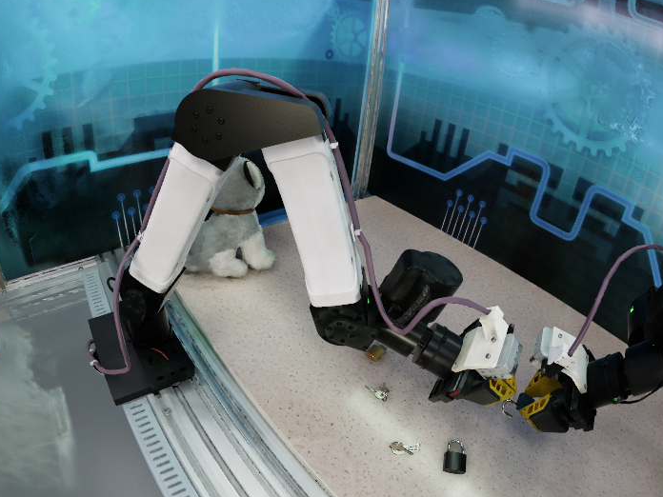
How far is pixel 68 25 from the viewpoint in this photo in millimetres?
403

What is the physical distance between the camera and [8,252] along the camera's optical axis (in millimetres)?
505

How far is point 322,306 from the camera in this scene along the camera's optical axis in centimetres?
36.9

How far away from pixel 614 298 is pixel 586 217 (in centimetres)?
20.4

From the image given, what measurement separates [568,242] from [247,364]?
2.425 feet

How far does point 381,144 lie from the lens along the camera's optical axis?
1046 millimetres

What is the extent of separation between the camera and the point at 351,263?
349 mm

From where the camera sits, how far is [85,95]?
0.494 m

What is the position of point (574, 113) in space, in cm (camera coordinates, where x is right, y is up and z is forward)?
(54.5, 28.3, 61.2)

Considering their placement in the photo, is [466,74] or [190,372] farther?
[466,74]

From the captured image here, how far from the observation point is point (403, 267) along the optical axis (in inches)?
14.22

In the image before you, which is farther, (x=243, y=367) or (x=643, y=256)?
(x=643, y=256)

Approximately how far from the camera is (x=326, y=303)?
0.366 meters

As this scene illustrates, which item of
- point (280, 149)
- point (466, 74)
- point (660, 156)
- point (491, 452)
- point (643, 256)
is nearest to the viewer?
point (280, 149)

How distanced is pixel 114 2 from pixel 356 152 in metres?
0.809

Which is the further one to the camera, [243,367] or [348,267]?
[243,367]

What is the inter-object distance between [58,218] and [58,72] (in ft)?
0.971

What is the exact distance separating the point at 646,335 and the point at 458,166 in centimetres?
70.2

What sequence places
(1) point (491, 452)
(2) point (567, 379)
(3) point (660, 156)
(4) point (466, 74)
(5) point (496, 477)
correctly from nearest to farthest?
(2) point (567, 379)
(5) point (496, 477)
(1) point (491, 452)
(3) point (660, 156)
(4) point (466, 74)

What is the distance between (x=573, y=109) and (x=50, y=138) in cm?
107.2

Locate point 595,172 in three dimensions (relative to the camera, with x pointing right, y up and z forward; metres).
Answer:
(0.588, 0.154, 0.616)

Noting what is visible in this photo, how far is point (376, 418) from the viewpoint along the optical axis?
0.458m

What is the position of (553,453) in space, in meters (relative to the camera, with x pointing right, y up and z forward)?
(0.350, -0.315, 0.407)
